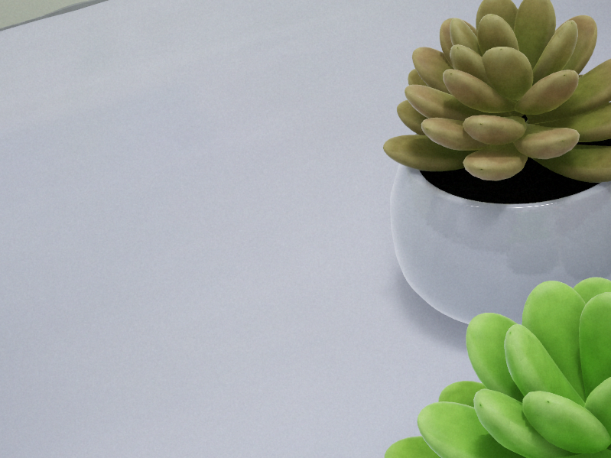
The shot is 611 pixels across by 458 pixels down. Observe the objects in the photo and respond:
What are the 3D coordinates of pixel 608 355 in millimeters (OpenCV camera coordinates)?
(43, 18, 160)

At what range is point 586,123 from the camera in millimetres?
252

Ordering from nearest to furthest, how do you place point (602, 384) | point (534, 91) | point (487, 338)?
point (602, 384), point (487, 338), point (534, 91)

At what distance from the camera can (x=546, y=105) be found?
23.9cm

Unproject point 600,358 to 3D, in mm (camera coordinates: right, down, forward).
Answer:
(42, 18, 161)

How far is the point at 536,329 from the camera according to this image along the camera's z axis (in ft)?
0.54

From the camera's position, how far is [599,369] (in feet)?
0.53

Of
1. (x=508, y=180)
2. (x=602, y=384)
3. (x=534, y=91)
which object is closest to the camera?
(x=602, y=384)

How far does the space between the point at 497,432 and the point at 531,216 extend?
0.10 m

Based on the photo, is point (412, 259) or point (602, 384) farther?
point (412, 259)

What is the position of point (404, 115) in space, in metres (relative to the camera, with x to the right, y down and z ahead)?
(0.024, -0.027, 0.270)

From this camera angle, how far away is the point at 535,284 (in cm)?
24.7

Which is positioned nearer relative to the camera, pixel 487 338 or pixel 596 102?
pixel 487 338

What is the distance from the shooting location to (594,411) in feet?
0.49

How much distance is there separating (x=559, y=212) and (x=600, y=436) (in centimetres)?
9.9

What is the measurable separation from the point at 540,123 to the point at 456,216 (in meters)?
0.03

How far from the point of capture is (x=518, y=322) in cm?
25.5

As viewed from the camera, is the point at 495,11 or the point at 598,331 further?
the point at 495,11

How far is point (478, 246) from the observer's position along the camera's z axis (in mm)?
248

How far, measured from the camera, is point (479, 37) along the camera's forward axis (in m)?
0.25

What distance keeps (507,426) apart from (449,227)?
0.10 metres

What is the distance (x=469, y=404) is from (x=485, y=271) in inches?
2.67

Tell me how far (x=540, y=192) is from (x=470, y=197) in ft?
0.05
